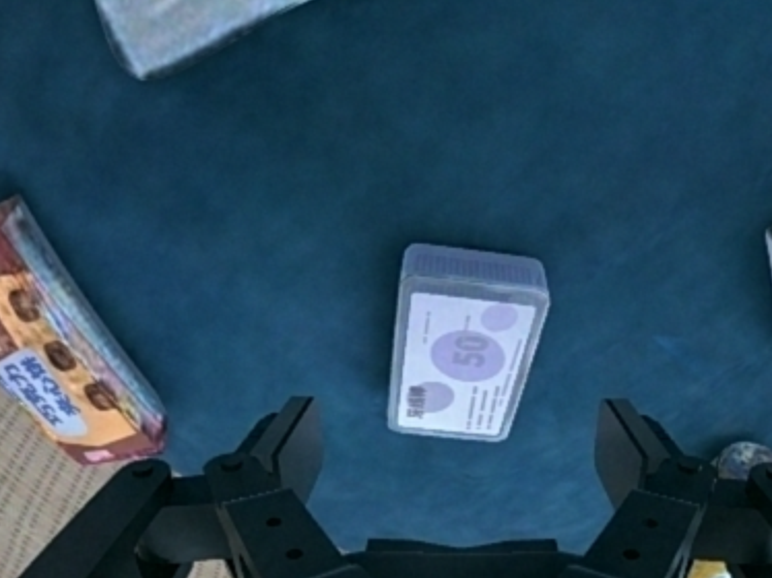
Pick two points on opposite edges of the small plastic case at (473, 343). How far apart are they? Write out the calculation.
True span ≈ 5.7 cm
Edge pixels: (394, 336), (534, 350)
Apparent span = √((534 − 394)² + (350 − 336)²) = 141 px
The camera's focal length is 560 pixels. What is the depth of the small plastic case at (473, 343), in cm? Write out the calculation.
Depth = focal length × true span ÷ apparent span = 560 × 5.7 ÷ 141 = 22.6 cm
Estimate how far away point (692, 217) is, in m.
0.21
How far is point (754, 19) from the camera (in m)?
0.16
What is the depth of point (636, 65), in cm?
17.8
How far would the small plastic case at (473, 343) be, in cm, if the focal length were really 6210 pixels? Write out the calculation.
Depth = focal length × true span ÷ apparent span = 6210 × 5.7 ÷ 141 = 251.0 cm
